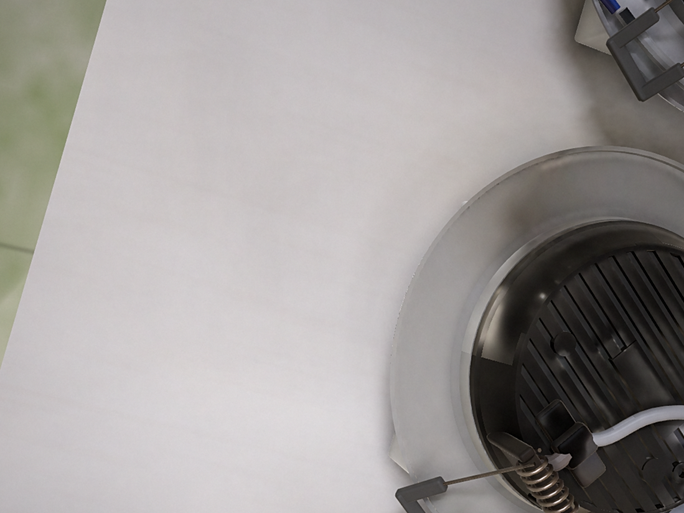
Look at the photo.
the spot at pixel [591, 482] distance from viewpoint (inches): 9
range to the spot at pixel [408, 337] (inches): 9
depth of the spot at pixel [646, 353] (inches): 9
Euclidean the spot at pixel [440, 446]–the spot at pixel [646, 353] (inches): 2
